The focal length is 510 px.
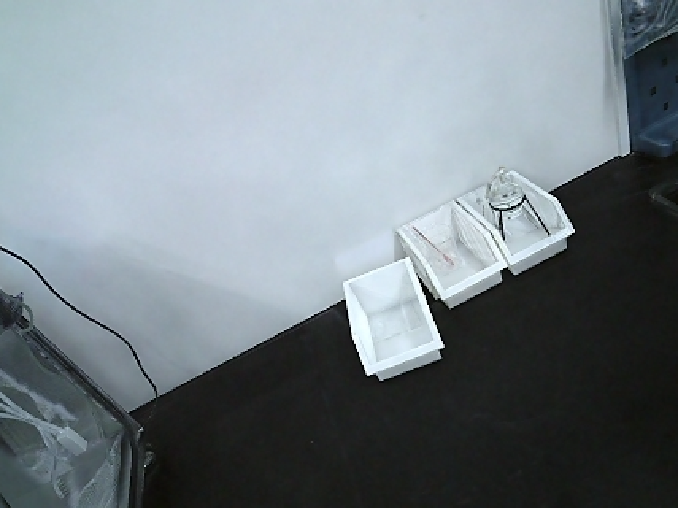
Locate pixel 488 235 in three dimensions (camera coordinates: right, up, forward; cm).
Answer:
(31.8, 3.9, 106.9)

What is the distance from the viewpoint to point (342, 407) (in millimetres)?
1019

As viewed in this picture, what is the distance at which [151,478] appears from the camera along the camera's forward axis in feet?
3.523

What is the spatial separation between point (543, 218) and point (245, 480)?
84.1 cm

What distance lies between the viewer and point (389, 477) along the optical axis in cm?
86.5

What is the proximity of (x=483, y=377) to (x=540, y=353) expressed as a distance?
0.115m

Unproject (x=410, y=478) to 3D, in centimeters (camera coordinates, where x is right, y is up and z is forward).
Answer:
(12.0, -37.7, 84.8)

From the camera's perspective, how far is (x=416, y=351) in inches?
38.22

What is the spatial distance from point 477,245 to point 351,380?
1.363ft

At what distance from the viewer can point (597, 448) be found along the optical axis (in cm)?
76.4

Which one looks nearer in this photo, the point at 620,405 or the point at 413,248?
the point at 620,405

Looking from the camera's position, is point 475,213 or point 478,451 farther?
point 475,213

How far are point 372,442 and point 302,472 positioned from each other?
0.461ft

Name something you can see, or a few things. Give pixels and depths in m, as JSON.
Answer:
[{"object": "clear glass vessel", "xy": [508, 199], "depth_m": 1.072}, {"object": "white bin", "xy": [407, 340], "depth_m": 1.081}]

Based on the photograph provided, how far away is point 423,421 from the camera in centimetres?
92.1

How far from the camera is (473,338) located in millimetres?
1019

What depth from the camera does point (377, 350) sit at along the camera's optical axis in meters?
1.095

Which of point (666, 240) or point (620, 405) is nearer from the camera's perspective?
point (620, 405)
